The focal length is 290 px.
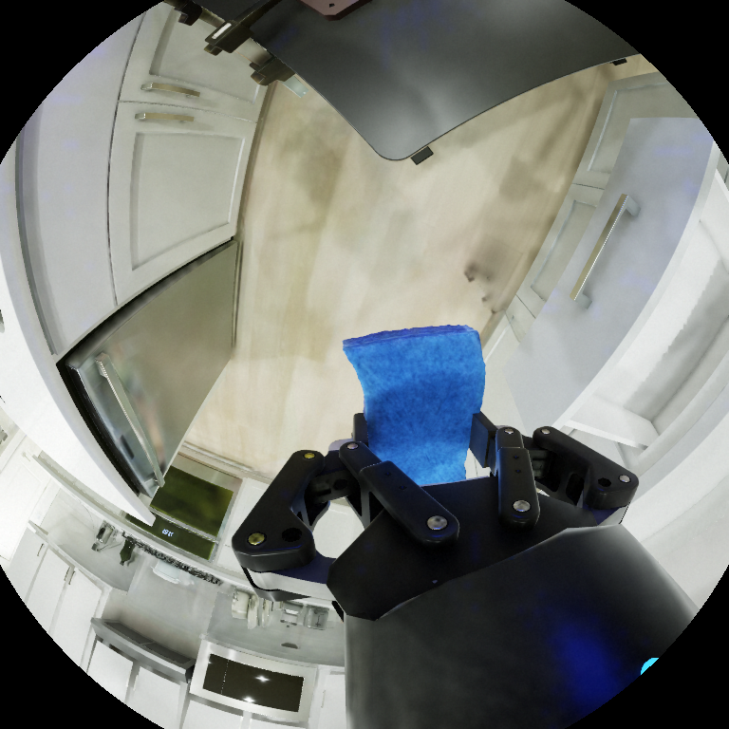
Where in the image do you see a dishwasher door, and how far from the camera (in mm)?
[157, 380], 665 mm

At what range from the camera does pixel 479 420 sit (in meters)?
0.137

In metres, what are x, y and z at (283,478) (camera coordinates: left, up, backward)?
(0.029, -0.041, -0.094)

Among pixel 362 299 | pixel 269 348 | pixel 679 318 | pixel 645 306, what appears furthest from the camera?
pixel 269 348

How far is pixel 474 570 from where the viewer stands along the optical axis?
0.053 metres

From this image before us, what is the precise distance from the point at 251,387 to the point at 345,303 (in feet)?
2.536

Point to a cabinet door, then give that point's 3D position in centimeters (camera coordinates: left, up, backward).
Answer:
(170,218), at (47.9, 36.0, -53.0)

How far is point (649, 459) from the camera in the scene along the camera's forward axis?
0.315m

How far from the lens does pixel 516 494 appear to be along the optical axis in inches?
2.77

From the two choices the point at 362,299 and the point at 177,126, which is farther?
the point at 362,299

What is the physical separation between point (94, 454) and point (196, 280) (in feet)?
1.877

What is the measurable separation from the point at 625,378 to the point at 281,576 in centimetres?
62.4

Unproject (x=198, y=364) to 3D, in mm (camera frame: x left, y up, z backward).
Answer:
(615, 2, -942)

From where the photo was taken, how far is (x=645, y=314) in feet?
0.621

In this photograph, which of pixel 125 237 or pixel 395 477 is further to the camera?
pixel 125 237

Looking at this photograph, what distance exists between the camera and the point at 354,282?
1.104 meters

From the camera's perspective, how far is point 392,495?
0.078m

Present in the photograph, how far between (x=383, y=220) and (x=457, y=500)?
3.380 ft

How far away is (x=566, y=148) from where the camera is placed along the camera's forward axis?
650 millimetres
